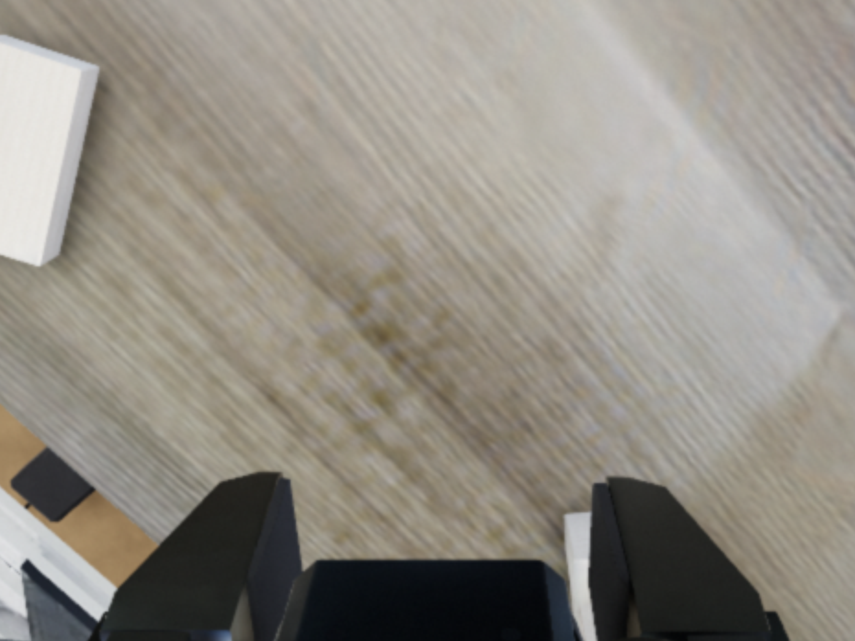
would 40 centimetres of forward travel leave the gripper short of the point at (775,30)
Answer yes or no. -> No.
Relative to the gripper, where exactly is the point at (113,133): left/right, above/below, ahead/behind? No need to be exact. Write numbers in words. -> Eleven centimetres to the left, then five centimetres up, then fourteen centimetres forward.
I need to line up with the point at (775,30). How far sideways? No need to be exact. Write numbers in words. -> Nine centimetres to the right.
